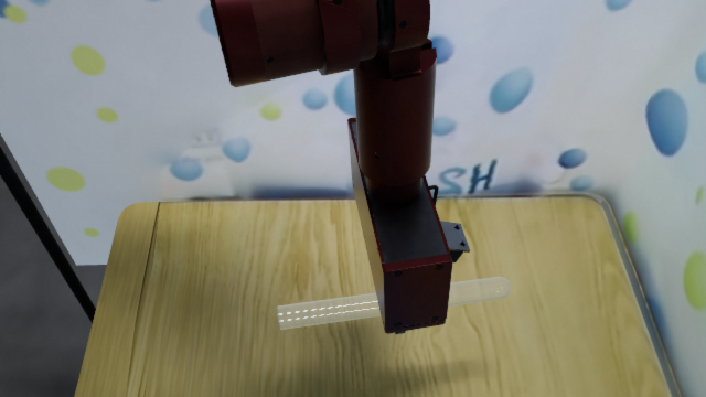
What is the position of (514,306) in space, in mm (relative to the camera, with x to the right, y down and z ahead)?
(177, 118, 708)

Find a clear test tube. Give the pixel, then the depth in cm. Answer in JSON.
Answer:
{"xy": [366, 310], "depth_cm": 53.2}

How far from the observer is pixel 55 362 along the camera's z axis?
1.452 meters

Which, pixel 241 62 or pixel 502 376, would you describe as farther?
pixel 502 376

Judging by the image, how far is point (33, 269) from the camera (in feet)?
5.279

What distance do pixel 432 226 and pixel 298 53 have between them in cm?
15.5

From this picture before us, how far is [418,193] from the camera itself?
1.397 feet

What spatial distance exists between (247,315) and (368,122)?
0.388 meters

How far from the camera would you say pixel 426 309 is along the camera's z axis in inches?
16.70

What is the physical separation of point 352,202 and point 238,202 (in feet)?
0.461

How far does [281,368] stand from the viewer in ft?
2.162

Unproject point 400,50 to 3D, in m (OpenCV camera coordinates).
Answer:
(0.025, -0.076, 0.331)

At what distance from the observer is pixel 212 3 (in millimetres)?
287

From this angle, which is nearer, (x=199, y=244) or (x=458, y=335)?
(x=458, y=335)

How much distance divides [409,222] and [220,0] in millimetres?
187

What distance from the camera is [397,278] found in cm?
39.2

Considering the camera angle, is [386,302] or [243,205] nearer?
[386,302]

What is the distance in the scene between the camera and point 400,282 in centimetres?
39.6
